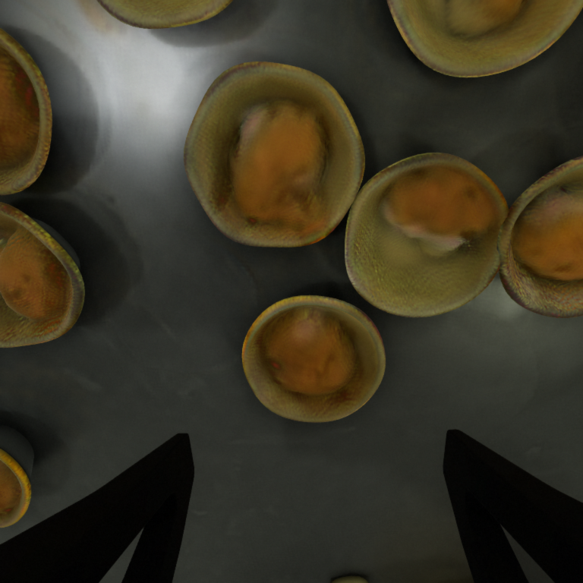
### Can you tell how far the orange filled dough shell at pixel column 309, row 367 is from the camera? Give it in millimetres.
about 147 mm

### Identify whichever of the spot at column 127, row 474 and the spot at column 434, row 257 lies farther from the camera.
the spot at column 434, row 257

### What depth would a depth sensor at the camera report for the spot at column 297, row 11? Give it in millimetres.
about 124 mm

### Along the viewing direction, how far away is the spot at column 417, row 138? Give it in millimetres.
about 136 mm

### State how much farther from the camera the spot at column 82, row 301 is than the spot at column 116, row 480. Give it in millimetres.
about 58 mm

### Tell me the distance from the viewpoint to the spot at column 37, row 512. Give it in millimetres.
about 206 mm

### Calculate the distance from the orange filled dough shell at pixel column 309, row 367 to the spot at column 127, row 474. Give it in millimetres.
about 77 mm

